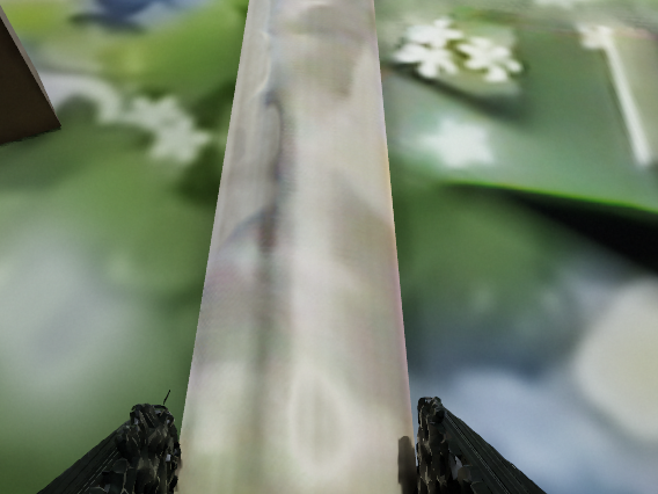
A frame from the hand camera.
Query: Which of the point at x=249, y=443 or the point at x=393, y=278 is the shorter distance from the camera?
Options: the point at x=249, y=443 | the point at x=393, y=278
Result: the point at x=249, y=443
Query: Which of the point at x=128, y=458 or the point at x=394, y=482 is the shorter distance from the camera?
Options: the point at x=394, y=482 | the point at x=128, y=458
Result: the point at x=128, y=458
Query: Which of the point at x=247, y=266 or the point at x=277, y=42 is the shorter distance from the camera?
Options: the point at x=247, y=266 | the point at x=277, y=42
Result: the point at x=247, y=266
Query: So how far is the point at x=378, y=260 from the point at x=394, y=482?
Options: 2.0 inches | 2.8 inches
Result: 2.0 inches
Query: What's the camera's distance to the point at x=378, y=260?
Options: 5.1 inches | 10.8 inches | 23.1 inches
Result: 5.1 inches
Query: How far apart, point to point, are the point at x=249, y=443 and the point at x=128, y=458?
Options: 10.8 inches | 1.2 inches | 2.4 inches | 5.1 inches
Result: 1.2 inches
